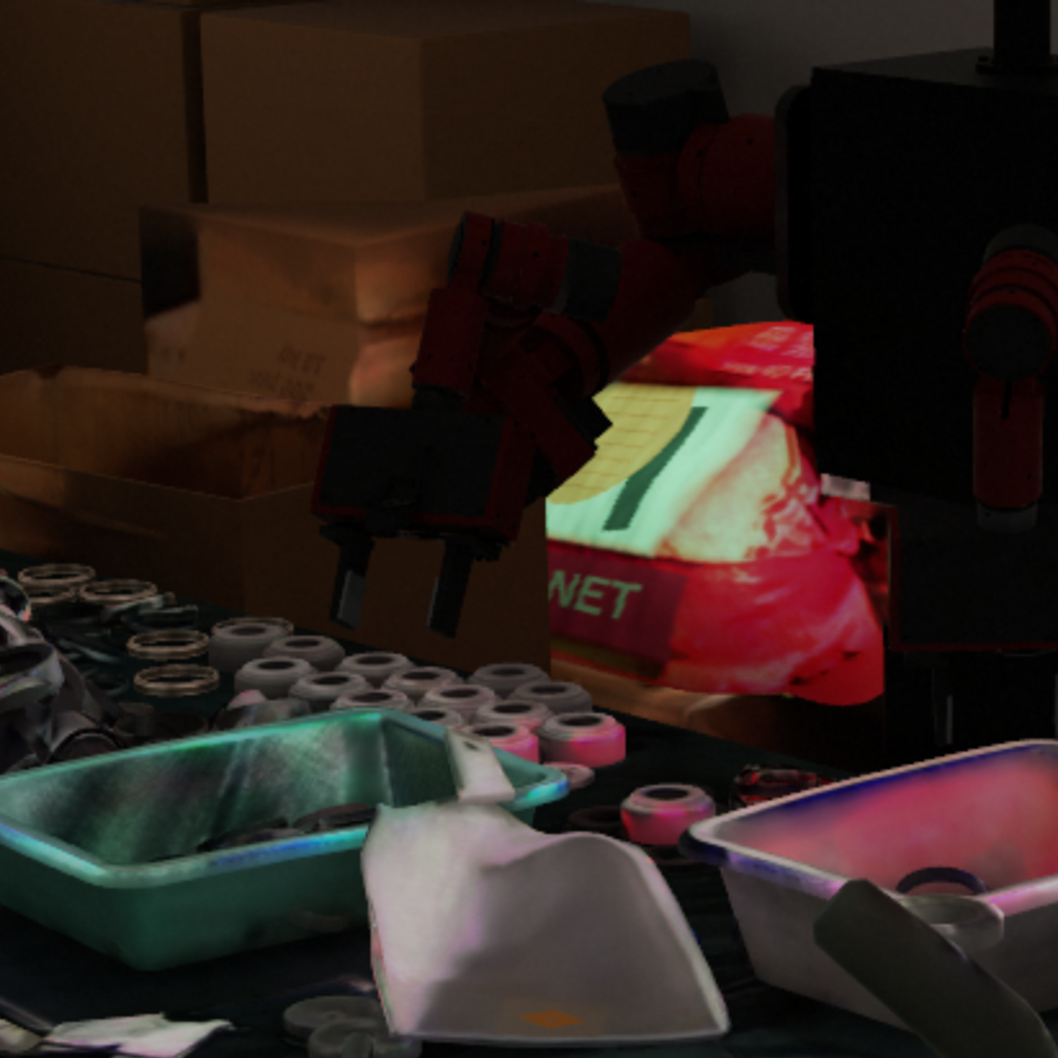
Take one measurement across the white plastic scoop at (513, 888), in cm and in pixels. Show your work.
Actual span ≈ 20.1 cm
Opposite edges: (365, 888), (668, 888)
Span in the image = 668 - 365 = 303 px
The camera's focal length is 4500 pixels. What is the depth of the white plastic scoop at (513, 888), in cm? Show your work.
Depth = focal length * actual span / span in the image = 4500 * 20.1 / 303 = 298.5 cm
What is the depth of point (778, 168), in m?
3.488
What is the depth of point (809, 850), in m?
2.973
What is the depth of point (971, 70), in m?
3.403
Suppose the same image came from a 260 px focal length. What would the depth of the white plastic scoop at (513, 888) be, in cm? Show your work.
Depth = focal length * actual span / span in the image = 260 * 20.1 / 303 = 17.2 cm
